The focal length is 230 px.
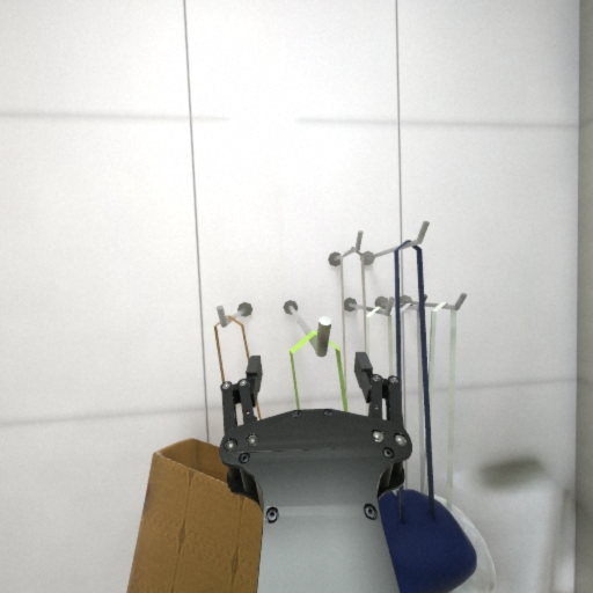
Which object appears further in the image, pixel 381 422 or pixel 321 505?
pixel 381 422

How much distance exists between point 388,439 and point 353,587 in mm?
52

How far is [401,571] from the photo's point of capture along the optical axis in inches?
12.69

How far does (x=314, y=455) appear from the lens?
0.10m

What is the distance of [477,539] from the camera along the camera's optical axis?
41.1 centimetres

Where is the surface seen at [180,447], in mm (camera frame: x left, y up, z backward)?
(195, -254, -393)

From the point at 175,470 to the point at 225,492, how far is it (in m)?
0.08

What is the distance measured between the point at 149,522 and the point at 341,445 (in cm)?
41.1

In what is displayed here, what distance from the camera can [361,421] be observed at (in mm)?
120

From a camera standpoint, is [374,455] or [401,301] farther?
[401,301]

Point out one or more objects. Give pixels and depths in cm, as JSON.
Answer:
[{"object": "navy blue bag", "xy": [439, 568], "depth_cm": 31.8}]

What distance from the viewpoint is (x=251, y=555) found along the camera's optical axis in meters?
0.30

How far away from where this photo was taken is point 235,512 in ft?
1.04

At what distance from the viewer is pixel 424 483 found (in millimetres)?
430

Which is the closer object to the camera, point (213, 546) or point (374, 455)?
point (374, 455)

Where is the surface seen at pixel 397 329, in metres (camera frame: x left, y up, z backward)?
(-0.153, -0.050, -0.353)

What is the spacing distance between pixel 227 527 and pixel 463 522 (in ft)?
1.38

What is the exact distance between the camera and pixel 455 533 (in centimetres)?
35.0
